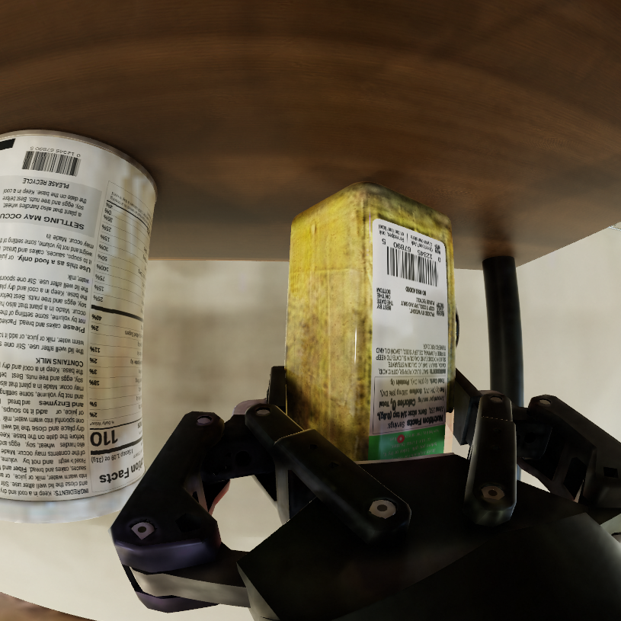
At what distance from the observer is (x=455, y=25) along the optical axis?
0.235 ft

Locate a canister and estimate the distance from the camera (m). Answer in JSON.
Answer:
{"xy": [56, 366], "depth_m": 0.103}

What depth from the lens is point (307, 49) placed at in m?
0.085

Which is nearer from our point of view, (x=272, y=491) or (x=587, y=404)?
(x=272, y=491)

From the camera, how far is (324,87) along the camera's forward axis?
0.101m

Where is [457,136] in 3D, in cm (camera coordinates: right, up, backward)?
(5.6, 6.6, -12.3)

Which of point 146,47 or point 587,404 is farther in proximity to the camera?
point 587,404

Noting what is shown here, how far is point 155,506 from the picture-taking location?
0.070 meters

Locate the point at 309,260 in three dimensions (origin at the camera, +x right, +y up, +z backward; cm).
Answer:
(0.0, 1.9, -14.6)

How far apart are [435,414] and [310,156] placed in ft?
0.369

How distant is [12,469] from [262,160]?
0.493 feet

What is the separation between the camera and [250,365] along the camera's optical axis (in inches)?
15.15

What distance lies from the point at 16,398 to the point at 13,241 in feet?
0.172

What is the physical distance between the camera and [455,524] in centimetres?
6.8

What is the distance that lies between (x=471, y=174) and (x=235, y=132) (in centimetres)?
10.4

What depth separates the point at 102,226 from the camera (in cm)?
12.2

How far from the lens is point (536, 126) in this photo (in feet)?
0.359

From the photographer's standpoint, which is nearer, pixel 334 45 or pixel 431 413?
pixel 334 45
